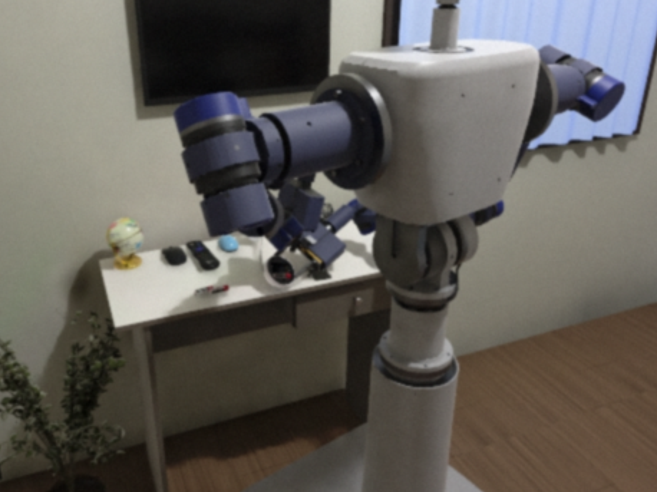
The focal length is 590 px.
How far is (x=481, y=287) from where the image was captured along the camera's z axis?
2456 millimetres

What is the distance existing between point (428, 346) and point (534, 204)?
4.892 ft

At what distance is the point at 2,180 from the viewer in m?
1.48

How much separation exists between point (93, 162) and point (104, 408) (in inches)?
33.07

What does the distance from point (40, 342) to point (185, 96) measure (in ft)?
2.82

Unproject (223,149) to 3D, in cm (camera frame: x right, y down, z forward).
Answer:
(-12.5, -11.4, 67.8)

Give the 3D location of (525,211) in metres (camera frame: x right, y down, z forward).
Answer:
(0.766, -0.141, 2.392)

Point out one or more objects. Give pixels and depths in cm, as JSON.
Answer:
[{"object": "small globe", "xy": [116, 234], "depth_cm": 153.4}, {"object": "desk drawer", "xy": [366, 294], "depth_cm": 165.5}]

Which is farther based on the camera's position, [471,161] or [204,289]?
[204,289]

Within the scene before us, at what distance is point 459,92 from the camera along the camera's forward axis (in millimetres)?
829

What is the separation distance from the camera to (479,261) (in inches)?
94.21

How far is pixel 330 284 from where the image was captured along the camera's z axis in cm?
156.5

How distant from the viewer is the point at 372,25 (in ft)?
5.83

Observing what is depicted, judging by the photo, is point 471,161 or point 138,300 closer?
point 471,161

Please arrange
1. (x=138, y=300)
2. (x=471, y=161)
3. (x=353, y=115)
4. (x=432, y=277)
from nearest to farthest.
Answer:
(x=353, y=115) → (x=471, y=161) → (x=432, y=277) → (x=138, y=300)

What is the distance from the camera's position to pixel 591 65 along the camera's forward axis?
114.8 centimetres

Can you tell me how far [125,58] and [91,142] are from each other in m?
0.25

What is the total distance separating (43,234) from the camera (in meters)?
1.59
